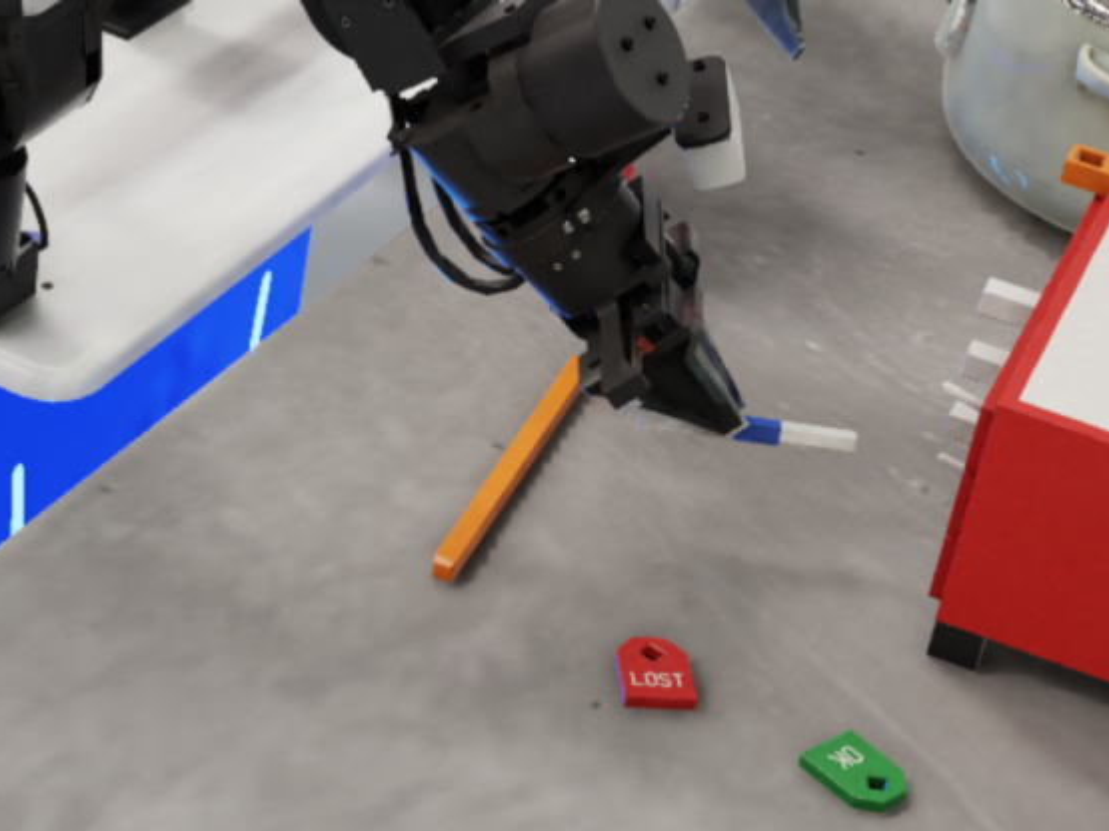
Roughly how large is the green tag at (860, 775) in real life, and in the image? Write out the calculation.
Real size ~ 4.1 cm
Opposite edges: (821, 744), (896, 804)
Size in pixels = sqrt((896 - 821)**2 + (804 - 744)**2) = 96 px
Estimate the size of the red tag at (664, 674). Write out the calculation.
Real size ~ 3.1 cm
Opposite edges: (617, 674), (691, 674)
Size in pixels = 691 - 617 = 74 px
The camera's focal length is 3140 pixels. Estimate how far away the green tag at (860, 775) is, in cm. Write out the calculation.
Depth = focal length * real size / size in pixels = 3140 * 4.1 / 96 = 134.1 cm
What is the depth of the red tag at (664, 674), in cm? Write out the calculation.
Depth = focal length * real size / size in pixels = 3140 * 3.1 / 74 = 131.5 cm
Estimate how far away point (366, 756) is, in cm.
122.7
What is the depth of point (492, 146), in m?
1.244
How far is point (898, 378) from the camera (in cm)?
153.9
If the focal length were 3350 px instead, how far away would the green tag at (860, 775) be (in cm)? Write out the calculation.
Depth = focal length * real size / size in pixels = 3350 * 4.1 / 96 = 143.1 cm
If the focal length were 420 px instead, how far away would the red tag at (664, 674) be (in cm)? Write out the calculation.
Depth = focal length * real size / size in pixels = 420 * 3.1 / 74 = 17.6 cm
